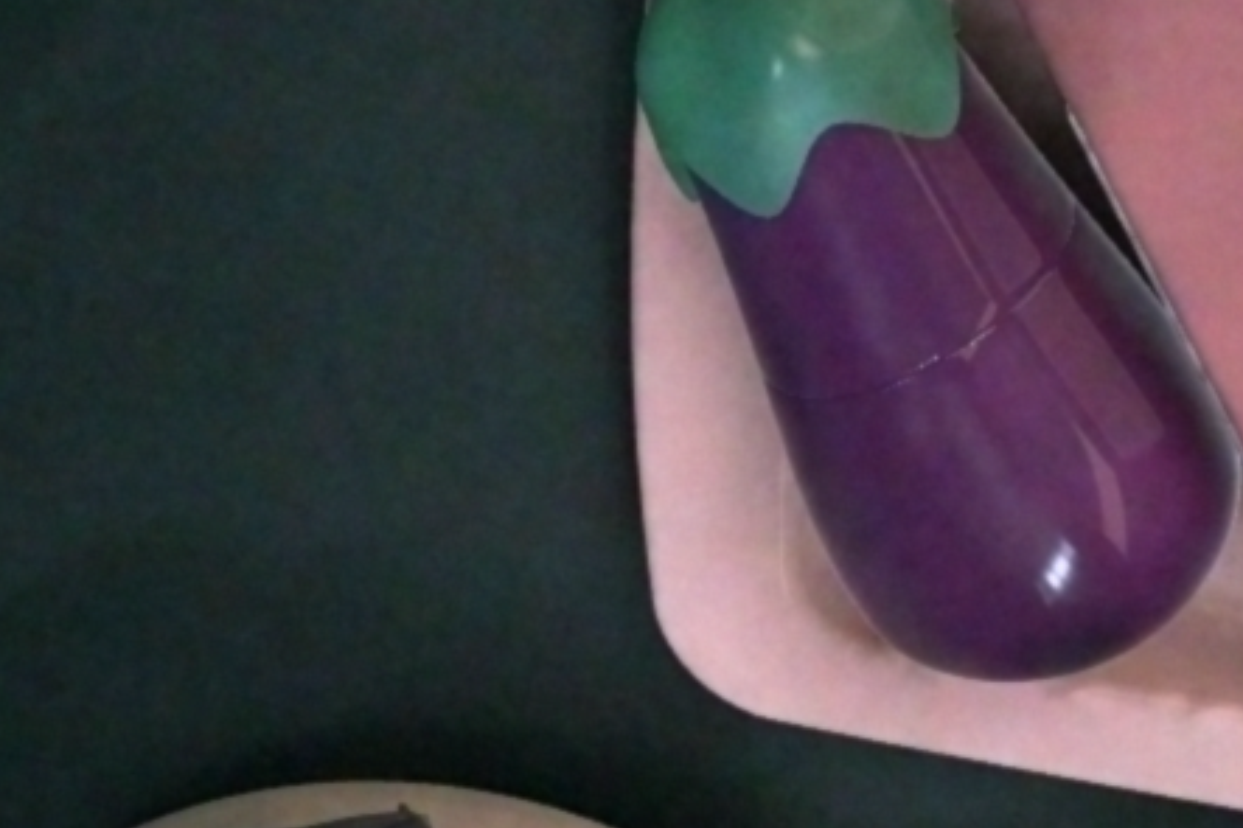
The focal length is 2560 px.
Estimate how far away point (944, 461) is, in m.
0.21
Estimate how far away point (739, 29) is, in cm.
19.9
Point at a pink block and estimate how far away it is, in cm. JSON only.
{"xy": [1188, 54], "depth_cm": 20.2}
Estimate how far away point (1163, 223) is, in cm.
20.7
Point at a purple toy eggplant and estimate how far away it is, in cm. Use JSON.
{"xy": [913, 296], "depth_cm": 20.7}
